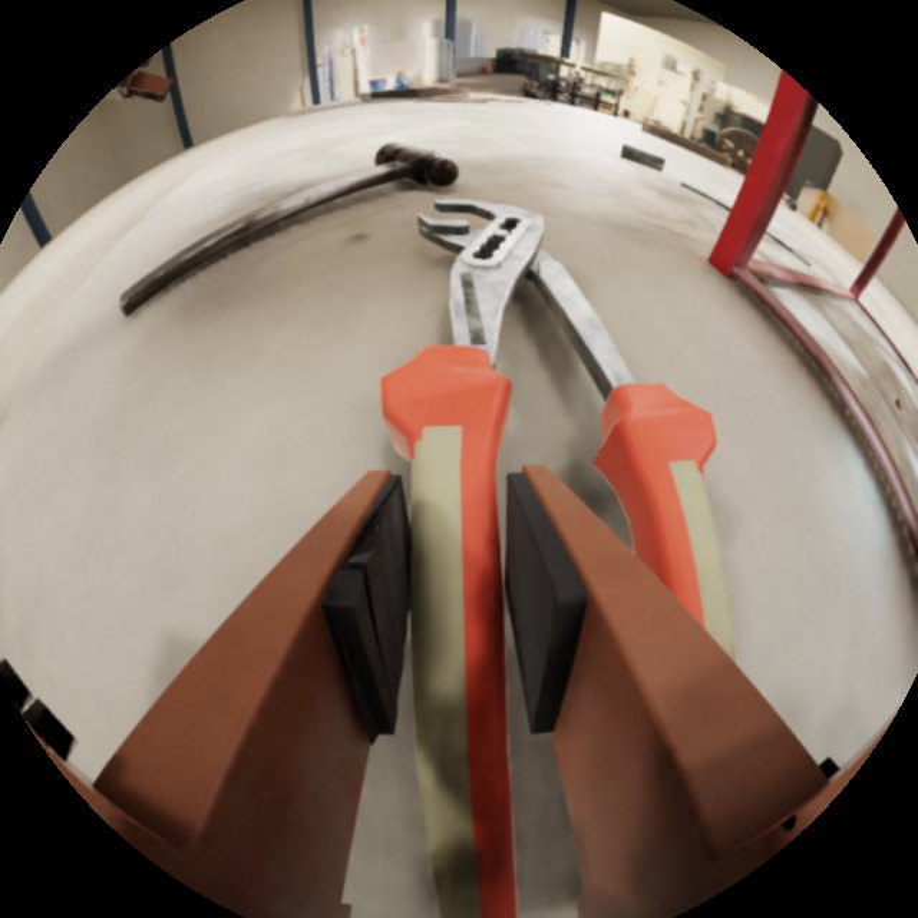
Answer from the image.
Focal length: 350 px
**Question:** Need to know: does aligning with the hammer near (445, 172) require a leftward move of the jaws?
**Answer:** Yes.

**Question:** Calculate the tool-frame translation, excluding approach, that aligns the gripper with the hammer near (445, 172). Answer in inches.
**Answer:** Left 0.4 in; up 7.4 in.

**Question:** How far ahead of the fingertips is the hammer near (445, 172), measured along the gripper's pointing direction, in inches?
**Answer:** 7.9 in.

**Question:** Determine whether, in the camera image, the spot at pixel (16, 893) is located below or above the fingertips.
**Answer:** Below.

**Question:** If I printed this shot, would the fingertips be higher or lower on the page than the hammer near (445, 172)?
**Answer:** Lower.

